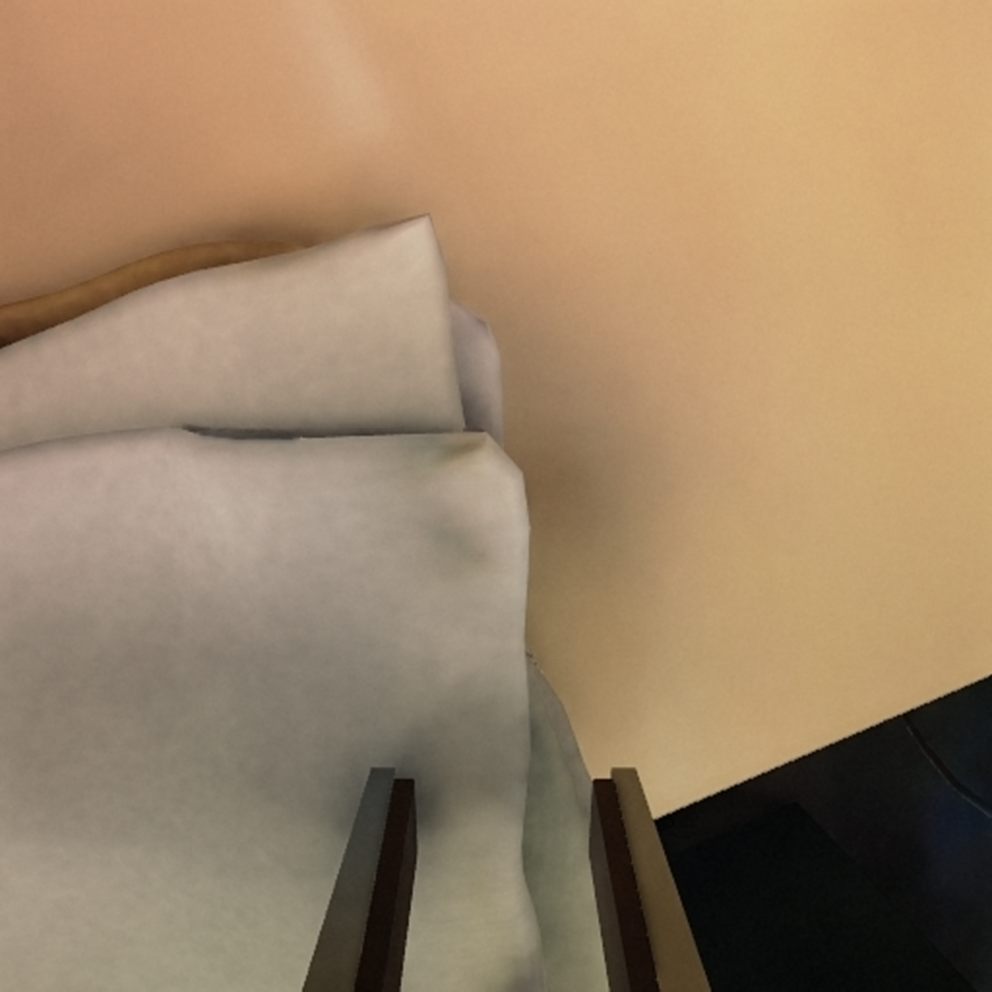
Operator check: the folded white towel near <274, 351> left or right of TCP?
a: right
b: left

b

To center the spot at <754, 179> on the gripper's axis, what sideways and vertical motion is required?
a: 7 centimeters left / 10 centimeters down
b: 7 centimeters right / 10 centimeters up
c: 7 centimeters right / 10 centimeters down
d: 7 centimeters left / 10 centimeters up

b

Is the spot at <789, 219> at a distance of less than 50 centimeters from the tips of the gripper fingers?
a: Yes
b: No

a

